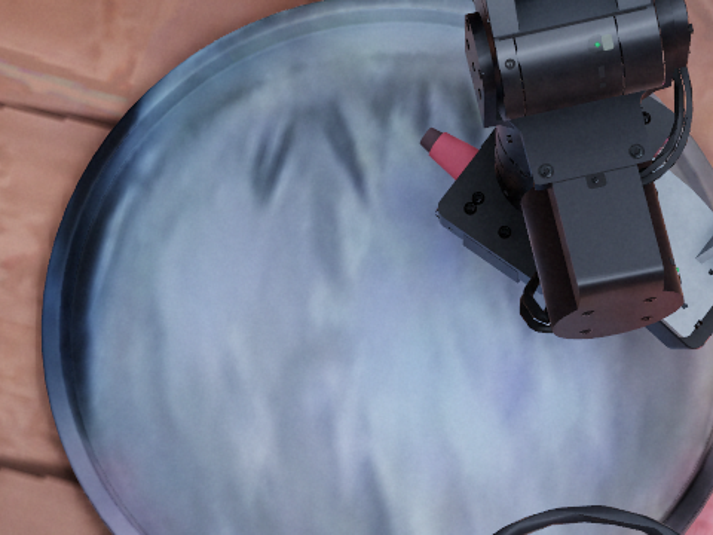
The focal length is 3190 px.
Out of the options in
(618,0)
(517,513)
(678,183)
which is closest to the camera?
(618,0)

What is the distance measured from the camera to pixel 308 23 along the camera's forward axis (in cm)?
160.5

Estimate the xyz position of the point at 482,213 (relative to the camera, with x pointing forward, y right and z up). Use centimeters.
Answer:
(143.0, 5.6, 2.4)

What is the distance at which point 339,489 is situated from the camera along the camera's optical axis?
152.2 centimetres

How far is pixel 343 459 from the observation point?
5.010 feet

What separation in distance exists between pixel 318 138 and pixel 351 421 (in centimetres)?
14.9

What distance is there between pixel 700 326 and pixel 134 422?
291mm

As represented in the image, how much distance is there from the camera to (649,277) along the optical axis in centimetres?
129.3

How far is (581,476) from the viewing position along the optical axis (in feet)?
4.984

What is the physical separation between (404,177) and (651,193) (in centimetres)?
26.8

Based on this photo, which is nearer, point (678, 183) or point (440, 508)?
point (678, 183)

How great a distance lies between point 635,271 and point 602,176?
4.2cm

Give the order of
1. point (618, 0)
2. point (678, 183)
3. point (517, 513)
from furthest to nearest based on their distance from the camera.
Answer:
1. point (517, 513)
2. point (678, 183)
3. point (618, 0)

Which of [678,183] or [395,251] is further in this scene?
[395,251]

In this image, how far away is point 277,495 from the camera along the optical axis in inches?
59.95

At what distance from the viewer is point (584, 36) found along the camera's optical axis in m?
1.261

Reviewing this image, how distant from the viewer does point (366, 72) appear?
1601 mm

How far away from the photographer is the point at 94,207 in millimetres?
1578

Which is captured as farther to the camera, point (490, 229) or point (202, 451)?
point (202, 451)

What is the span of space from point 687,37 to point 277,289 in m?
0.344

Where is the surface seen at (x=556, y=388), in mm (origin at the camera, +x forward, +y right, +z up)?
(1535, 96, -58)

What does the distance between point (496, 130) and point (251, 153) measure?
23.2 cm

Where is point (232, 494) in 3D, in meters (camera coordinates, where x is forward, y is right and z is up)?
(1.524, -0.059, -0.108)
